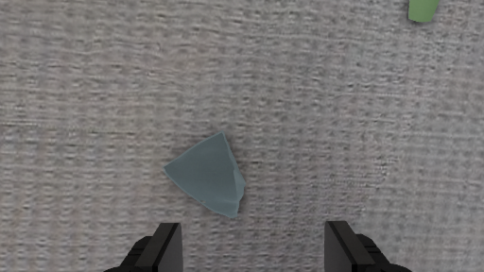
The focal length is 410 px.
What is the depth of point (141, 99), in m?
0.256
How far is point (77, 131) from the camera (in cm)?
25.2
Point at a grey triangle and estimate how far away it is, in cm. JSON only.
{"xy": [211, 185], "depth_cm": 24.4}
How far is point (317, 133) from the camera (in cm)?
27.7
